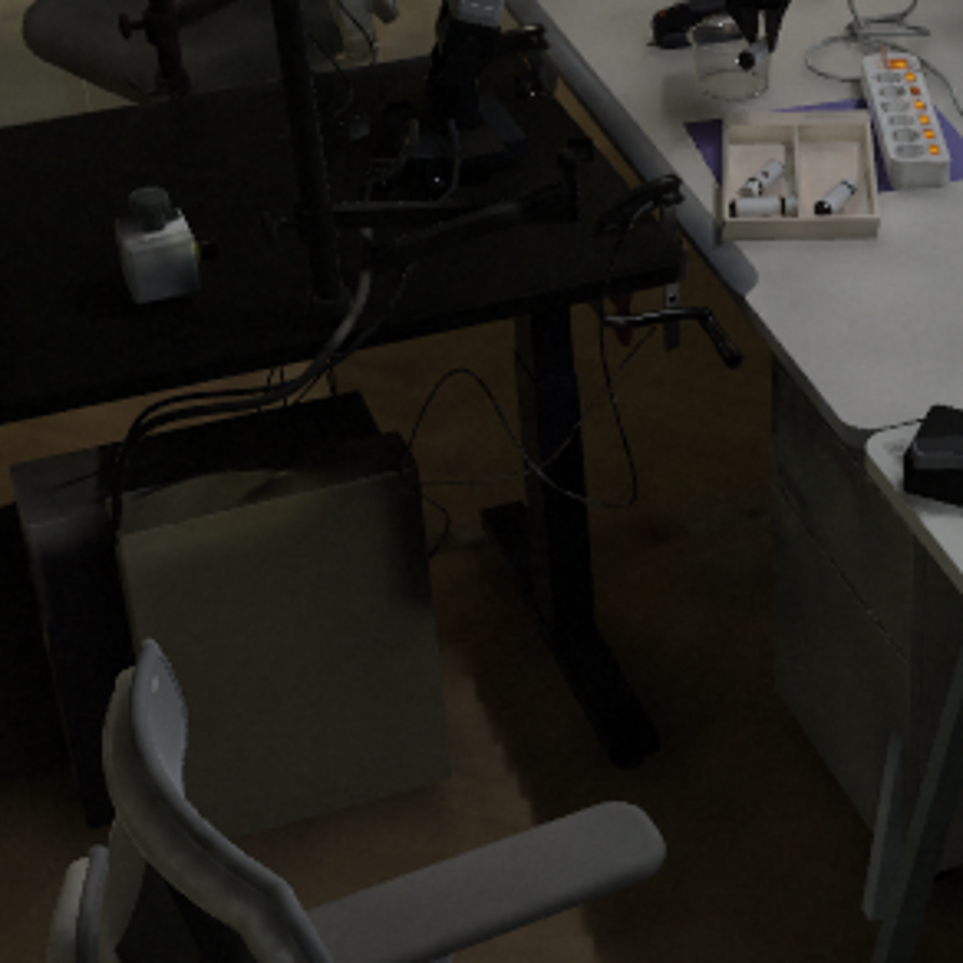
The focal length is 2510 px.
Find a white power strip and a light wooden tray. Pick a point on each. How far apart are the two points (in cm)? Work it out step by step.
White power strip: pixel (892, 87), depth ≈ 321.4 cm
Light wooden tray: pixel (806, 146), depth ≈ 314.9 cm
Gap across the image ≈ 13.7 cm
Depth gap = 321.4 - 314.9 = 6.5 cm
Distance = √(gap across the image² + depth gap²) = √(13.7² + 6.5²) = 15.2 cm
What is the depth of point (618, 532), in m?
3.692
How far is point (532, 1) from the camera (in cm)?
355.9
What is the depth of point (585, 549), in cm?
332.6
